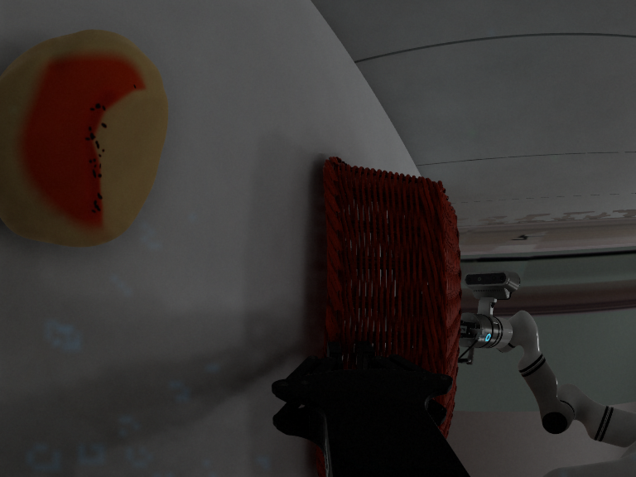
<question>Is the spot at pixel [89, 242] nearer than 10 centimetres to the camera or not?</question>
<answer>yep</answer>
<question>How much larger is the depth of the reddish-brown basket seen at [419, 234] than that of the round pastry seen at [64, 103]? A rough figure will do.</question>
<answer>17 centimetres</answer>
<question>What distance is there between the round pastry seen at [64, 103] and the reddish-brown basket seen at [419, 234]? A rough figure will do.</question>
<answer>21 centimetres</answer>
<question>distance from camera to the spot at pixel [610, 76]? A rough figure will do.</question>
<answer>27 centimetres</answer>
